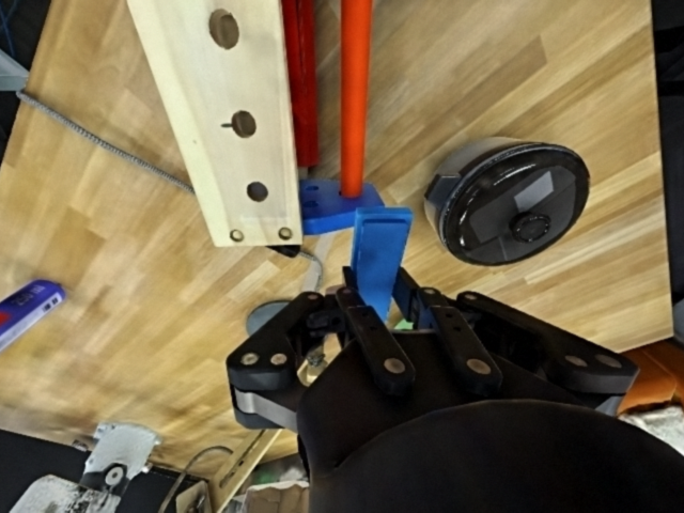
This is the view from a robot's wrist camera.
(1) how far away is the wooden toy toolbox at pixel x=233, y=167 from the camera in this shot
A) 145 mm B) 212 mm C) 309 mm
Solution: A) 145 mm
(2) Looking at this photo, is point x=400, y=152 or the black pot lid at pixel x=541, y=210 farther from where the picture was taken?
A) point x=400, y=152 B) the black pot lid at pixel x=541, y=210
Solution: A) point x=400, y=152
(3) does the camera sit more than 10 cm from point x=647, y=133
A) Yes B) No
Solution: A) Yes
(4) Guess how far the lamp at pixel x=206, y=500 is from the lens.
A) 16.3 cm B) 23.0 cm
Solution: B) 23.0 cm
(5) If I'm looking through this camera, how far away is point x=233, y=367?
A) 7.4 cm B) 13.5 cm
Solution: A) 7.4 cm
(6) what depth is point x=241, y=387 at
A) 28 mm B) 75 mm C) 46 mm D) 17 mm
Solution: B) 75 mm
